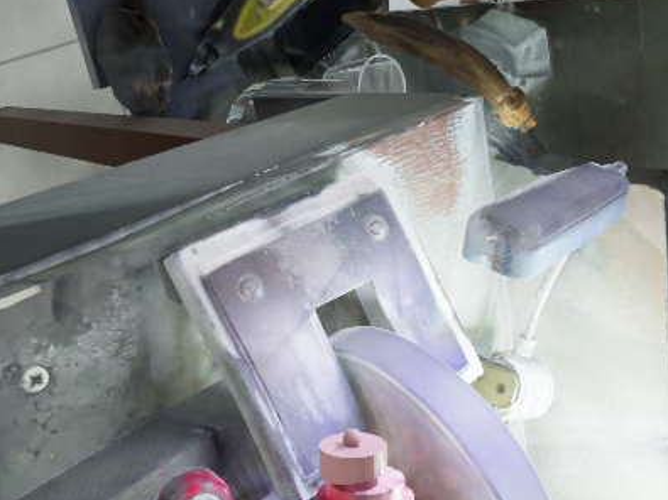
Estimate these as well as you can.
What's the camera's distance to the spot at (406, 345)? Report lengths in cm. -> 28.0 centimeters.
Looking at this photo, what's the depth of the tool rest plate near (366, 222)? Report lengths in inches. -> 12.2 inches.
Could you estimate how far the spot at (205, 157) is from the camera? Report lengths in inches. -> 15.2 inches.
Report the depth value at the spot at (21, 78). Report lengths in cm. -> 107.0 centimeters.
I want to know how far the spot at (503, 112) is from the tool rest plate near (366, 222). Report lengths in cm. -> 11.8 centimeters.
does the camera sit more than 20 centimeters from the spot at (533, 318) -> Yes.
